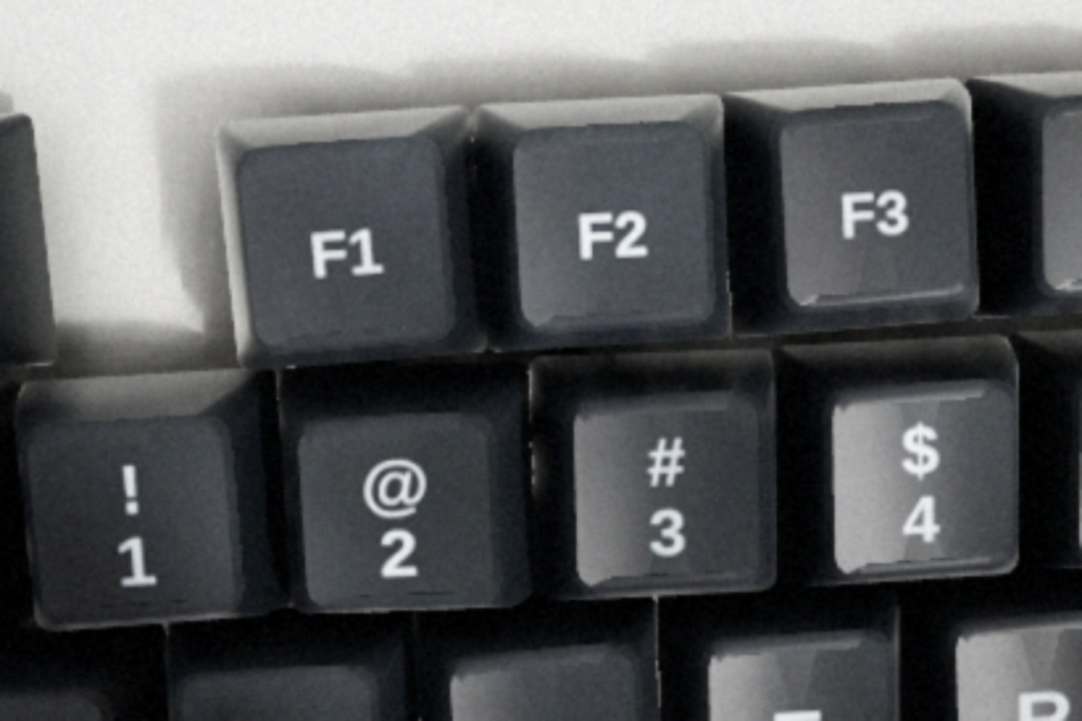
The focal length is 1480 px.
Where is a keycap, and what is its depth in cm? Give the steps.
Location: (877, 488)
Edges: (894, 339), (900, 581)
Apparent size = √((900 - 894)² + (581 - 339)²) = 242 px
Real size ≈ 1.8 cm
Depth = focal length · real size / apparent size = 1480 · 1.8 / 242 = 11.0 cm
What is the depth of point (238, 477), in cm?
10.1
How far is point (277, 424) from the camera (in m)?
0.108
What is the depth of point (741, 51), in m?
0.111
